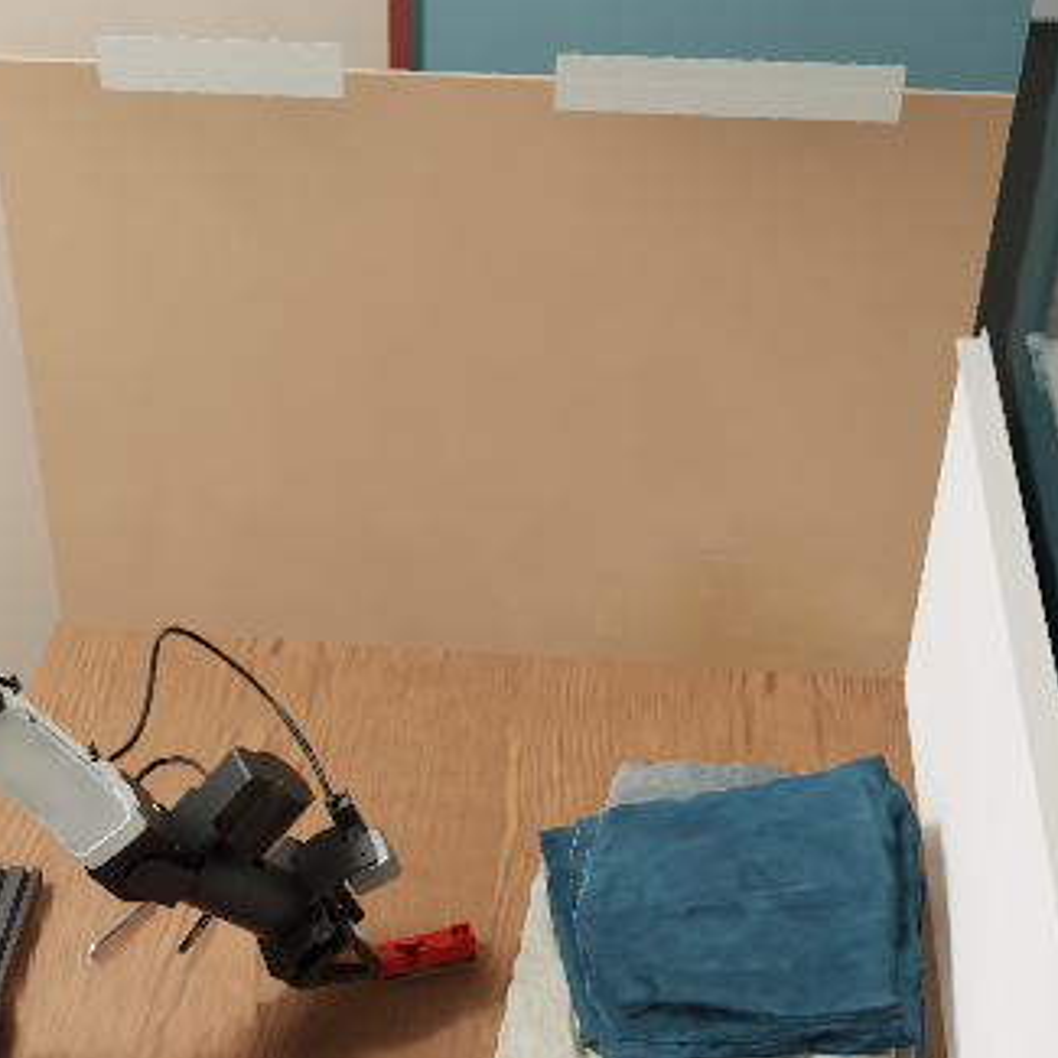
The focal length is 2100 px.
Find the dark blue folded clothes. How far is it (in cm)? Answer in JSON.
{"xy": [636, 906], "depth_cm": 165.5}
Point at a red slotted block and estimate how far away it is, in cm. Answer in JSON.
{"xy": [411, 961], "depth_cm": 170.7}
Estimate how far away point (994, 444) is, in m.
1.632
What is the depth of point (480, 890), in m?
1.783
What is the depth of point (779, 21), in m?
1.622
